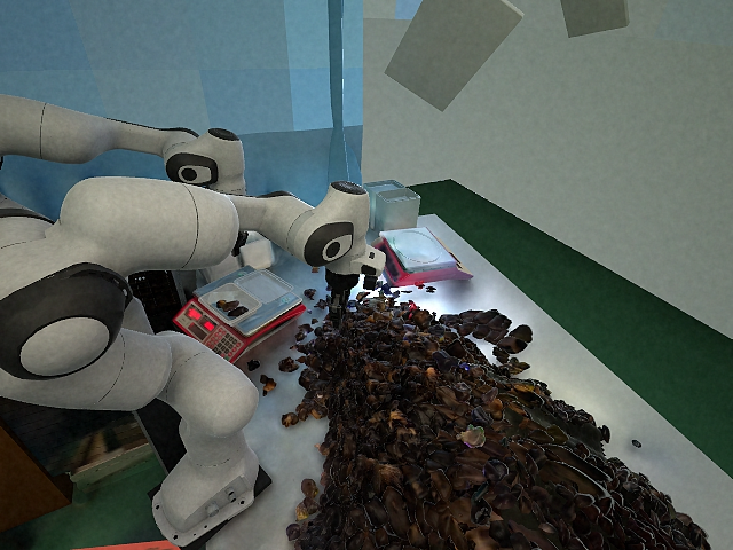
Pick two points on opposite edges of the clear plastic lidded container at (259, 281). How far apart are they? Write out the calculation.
Physical span ≈ 25.2 cm
Edge pixels: (213, 313), (281, 279)
Span in the image = √((281 − 213)² + (313 − 279)²) = 76 px
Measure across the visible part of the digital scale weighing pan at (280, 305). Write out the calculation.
Physical span ≈ 21.9 cm
Edge pixels: (238, 331), (295, 294)
Span in the image = √((295 − 238)² + (331 − 294)²) = 68 px
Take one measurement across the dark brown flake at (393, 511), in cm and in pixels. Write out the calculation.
Physical span ≈ 9.2 cm
Edge pixels: (365, 511), (414, 511)
Span in the image = 414 − 365 = 49 px
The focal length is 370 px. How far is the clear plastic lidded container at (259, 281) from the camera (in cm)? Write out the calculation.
Distance from the camera = focal length × physical span / span in the image = 370 × 25.2 / 76 = 122.7 cm
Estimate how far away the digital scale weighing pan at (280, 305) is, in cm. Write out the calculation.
Distance from the camera = focal length × physical span / span in the image = 370 × 21.9 / 68 = 119.2 cm
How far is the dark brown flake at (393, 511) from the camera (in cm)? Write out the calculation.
Distance from the camera = focal length × physical span / span in the image = 370 × 9.2 / 49 = 69.5 cm
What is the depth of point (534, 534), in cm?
67.3
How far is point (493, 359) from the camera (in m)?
1.20
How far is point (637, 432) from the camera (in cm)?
101.0
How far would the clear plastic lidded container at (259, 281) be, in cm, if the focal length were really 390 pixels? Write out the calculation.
Distance from the camera = focal length × physical span / span in the image = 390 × 25.2 / 76 = 129.3 cm
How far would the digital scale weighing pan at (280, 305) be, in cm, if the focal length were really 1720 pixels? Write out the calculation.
Distance from the camera = focal length × physical span / span in the image = 1720 × 21.9 / 68 = 553.9 cm
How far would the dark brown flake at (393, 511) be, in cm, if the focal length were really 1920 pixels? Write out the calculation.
Distance from the camera = focal length × physical span / span in the image = 1920 × 9.2 / 49 = 360.5 cm
